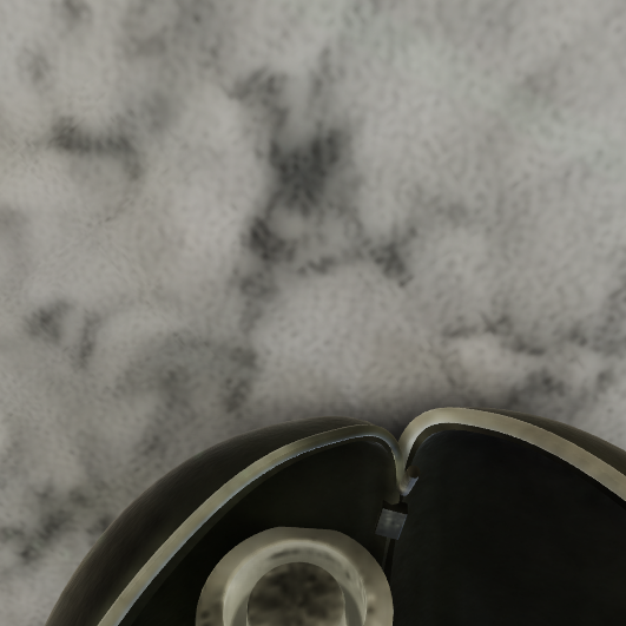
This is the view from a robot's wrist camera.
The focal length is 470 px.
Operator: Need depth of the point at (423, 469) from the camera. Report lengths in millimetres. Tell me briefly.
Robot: Close to 94 millimeters.
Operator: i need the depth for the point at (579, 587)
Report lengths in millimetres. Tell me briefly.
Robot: The point at (579, 587) sits about 94 millimeters away.
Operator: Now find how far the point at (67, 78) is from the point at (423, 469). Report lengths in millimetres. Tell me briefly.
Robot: Looks like 98 millimeters.
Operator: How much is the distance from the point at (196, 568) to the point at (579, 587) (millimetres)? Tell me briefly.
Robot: Somewhere around 79 millimeters.
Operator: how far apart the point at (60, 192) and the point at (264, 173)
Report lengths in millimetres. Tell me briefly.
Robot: roughly 38 millimeters
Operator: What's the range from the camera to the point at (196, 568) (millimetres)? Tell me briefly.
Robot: I'd say 98 millimeters.
